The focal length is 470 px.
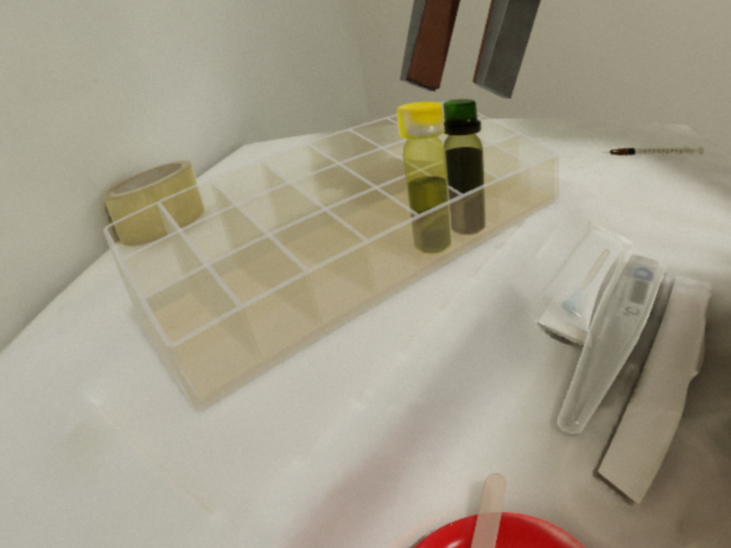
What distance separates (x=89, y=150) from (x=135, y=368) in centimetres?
29.0

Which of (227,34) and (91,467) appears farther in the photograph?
(227,34)

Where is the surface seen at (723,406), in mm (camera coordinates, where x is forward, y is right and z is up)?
(144, 142, -49)

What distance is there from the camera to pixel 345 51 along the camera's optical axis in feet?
3.785

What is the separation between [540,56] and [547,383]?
4.137 ft

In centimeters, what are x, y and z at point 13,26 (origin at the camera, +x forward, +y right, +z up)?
(27.4, -28.7, 20.6)

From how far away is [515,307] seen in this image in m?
0.200

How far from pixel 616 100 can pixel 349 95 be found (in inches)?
29.84

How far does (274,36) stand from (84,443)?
767mm

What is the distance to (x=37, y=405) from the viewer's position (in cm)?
18.6

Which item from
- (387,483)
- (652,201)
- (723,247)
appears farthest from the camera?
(652,201)

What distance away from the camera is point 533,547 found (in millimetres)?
117

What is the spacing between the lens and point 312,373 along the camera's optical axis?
0.169m

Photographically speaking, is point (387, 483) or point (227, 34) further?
point (227, 34)

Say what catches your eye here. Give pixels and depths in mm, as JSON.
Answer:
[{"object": "translucent vial rack", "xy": [273, 250], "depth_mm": 192}, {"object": "white flat wrapper", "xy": [682, 318], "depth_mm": 187}, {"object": "yellow capped tube", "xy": [431, 177], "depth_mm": 203}, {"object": "digital thermometer", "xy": [617, 343], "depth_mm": 174}, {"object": "sealed clear packet", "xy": [561, 299], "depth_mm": 206}]

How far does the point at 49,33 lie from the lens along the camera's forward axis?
0.313m

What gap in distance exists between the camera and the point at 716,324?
185mm

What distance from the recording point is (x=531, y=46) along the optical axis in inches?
45.78
